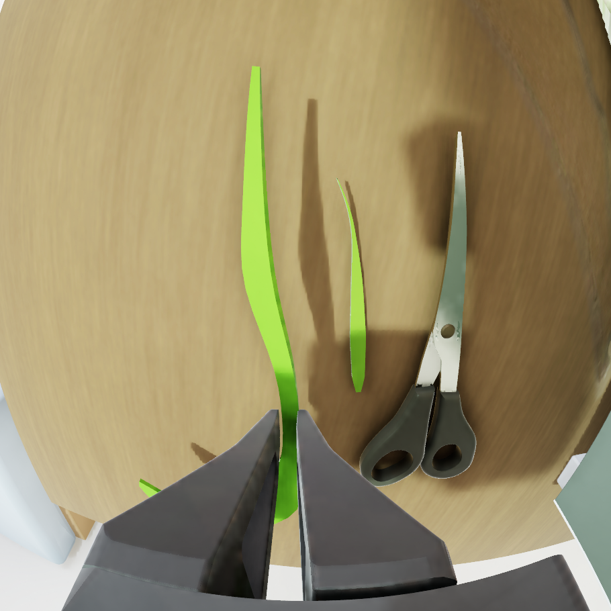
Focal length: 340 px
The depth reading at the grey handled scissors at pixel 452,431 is 0.13 m.
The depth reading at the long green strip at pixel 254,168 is 0.08 m.
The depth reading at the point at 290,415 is 0.10 m.
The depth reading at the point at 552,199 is 0.10 m.
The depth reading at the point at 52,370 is 0.14 m.
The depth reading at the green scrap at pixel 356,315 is 0.12 m.
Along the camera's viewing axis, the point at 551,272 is 0.12 m out.
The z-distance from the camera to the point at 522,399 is 0.14 m.
